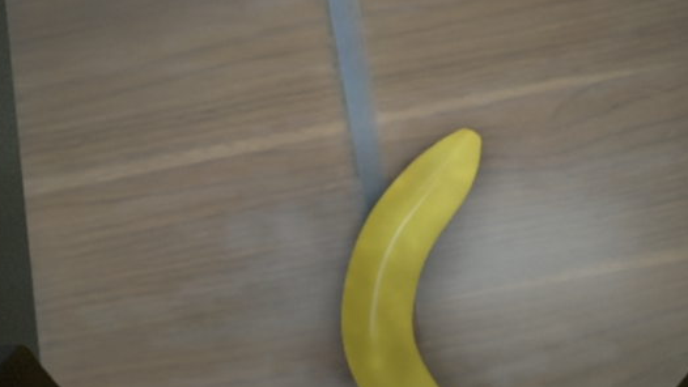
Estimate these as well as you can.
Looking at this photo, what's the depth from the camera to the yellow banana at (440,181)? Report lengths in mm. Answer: It's about 218 millimeters away.
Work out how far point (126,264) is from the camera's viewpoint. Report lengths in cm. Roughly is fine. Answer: Roughly 27 centimeters from the viewpoint.
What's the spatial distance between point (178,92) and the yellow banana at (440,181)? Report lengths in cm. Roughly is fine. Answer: approx 17 centimeters
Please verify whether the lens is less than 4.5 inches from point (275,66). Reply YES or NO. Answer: NO
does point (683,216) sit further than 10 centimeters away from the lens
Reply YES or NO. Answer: YES
